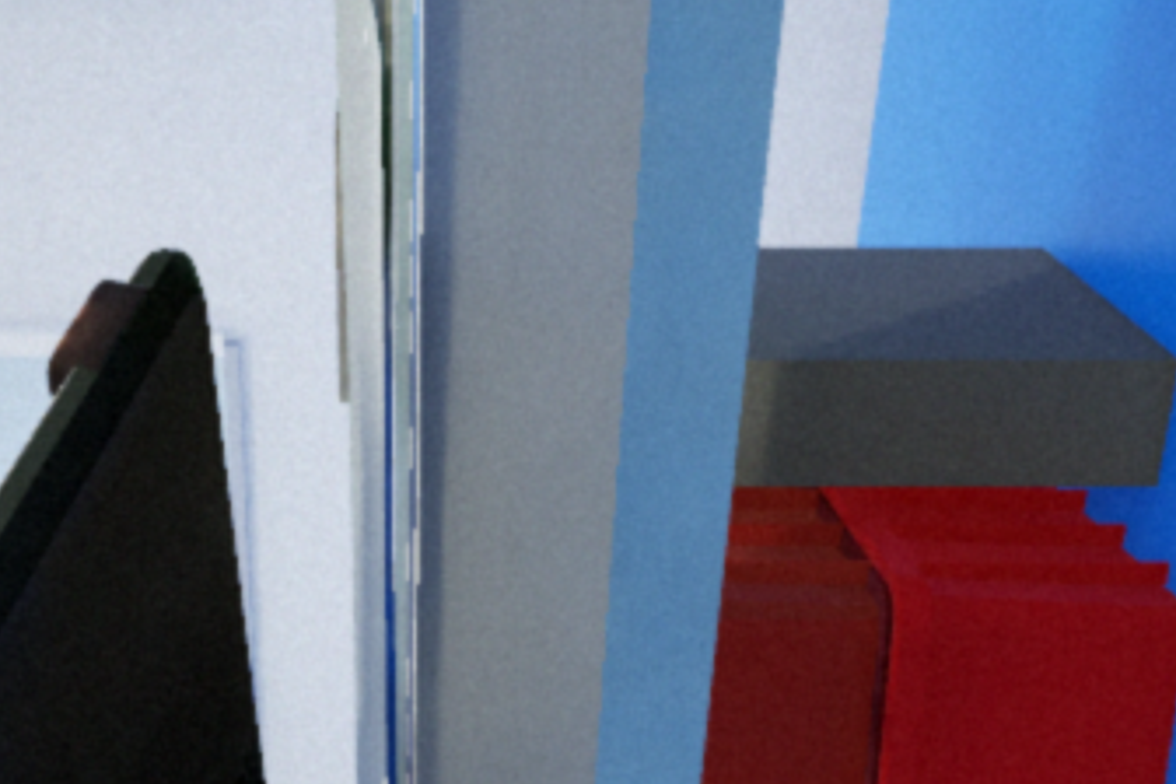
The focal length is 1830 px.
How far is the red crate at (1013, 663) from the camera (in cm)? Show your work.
Real size ≈ 29.0 cm
Edges: (882, 729), (1175, 708)
Size in pixels = √((1175 - 882)² + (729 - 708)²) = 294 px
Distance from the camera = focal length · real size / size in pixels = 1830 · 29.0 / 294 = 180.5 cm
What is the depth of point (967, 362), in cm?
174.3
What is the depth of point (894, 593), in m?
1.69
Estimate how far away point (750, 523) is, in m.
1.86
